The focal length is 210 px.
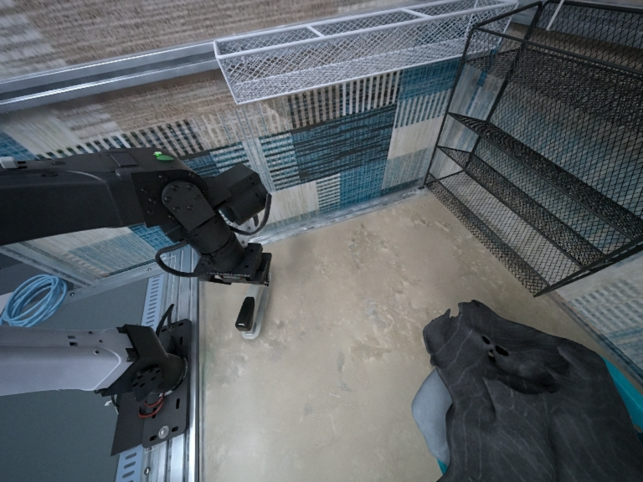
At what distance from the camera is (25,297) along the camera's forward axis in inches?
20.66

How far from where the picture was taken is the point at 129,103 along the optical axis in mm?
340

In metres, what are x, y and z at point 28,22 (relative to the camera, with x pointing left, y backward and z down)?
(0.350, -0.256, -0.261)

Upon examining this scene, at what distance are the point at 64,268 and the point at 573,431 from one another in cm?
90.1

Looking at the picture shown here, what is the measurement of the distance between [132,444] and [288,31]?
0.698 metres

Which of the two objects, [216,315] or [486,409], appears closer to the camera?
[486,409]

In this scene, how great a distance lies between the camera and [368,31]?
274 millimetres

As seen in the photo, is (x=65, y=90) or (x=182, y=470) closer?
(x=65, y=90)

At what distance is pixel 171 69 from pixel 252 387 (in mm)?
527

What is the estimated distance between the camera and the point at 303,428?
13.92 inches

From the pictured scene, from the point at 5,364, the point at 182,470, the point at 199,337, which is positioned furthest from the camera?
the point at 199,337

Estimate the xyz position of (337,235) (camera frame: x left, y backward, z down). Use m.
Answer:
(-0.044, -0.578, -0.015)

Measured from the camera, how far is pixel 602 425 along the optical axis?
0.213 m

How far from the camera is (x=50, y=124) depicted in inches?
12.97

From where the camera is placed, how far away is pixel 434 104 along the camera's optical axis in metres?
0.515

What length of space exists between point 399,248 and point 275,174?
357 millimetres

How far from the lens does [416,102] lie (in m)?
0.496

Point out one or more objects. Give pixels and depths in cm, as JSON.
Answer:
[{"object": "black wire mesh rack", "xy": [523, 46], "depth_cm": 34.7}, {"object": "white wire mesh basket", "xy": [237, 54], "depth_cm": 25.0}]
